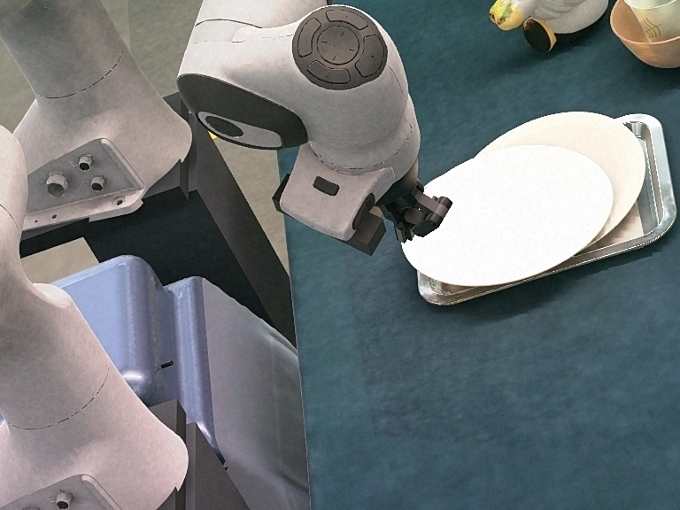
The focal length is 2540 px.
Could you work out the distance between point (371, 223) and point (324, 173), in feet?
roughly 0.2 ft
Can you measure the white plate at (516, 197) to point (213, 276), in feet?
roughly 1.5 ft
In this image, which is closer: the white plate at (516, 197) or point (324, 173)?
point (324, 173)
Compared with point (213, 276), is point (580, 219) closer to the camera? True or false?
true
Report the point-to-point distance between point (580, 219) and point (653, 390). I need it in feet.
roughly 0.8 ft
